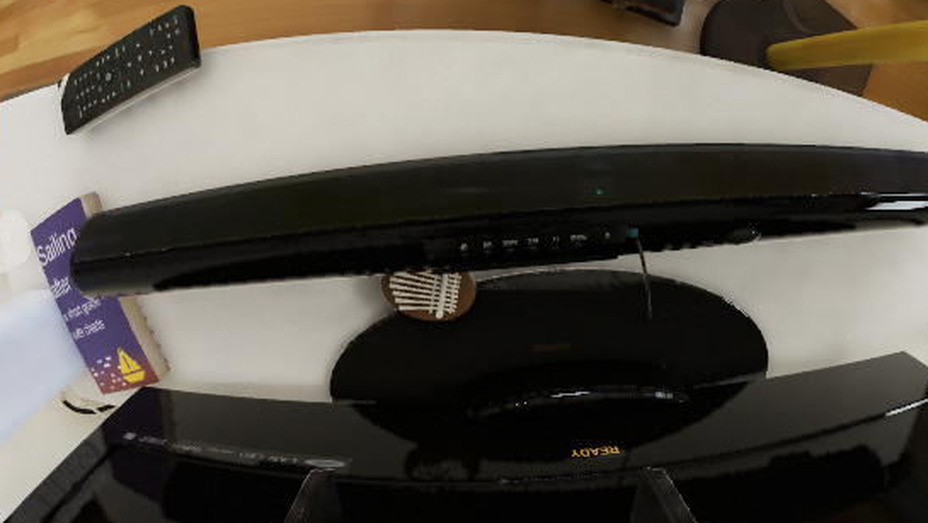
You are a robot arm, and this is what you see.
Based on this wrist cam shot, is the black remote control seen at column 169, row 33 left of where the TCP is now?
a: Yes
b: No

a

offset fingertips→the black soundbar seen at column 363, row 229, gripper frame, all three axes
a: 0.068 meters to the left, 0.062 meters up, 0.140 meters forward
b: 0.068 meters to the right, 0.062 meters up, 0.140 meters forward
c: 0.068 meters to the left, 0.062 meters down, 0.140 meters forward
d: 0.068 meters to the right, 0.062 meters down, 0.140 meters forward

a

How should the jaws travel relative to themselves to get to pixel column 320, row 242?
a: 0.094 meters to the left, 0.054 meters up, 0.140 meters forward
b: 0.094 meters to the right, 0.054 meters down, 0.140 meters forward
c: 0.094 meters to the right, 0.054 meters up, 0.140 meters forward
d: 0.094 meters to the left, 0.054 meters down, 0.140 meters forward

a

distance camera pixel column 595, row 372
a: 0.501 meters
b: 0.338 meters

b

